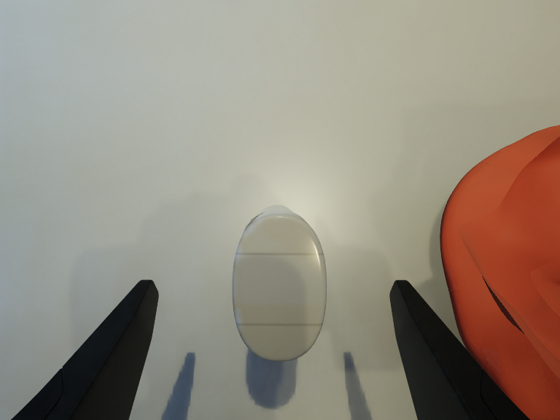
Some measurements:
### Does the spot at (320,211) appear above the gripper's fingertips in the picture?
Yes

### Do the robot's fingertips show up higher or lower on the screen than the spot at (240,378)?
Higher

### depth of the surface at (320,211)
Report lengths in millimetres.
~227 mm

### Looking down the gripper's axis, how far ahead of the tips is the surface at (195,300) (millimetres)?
~45 mm

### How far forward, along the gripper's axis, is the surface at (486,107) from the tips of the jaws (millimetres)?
~174 mm

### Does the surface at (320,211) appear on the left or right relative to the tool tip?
Right

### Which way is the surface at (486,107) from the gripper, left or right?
Right

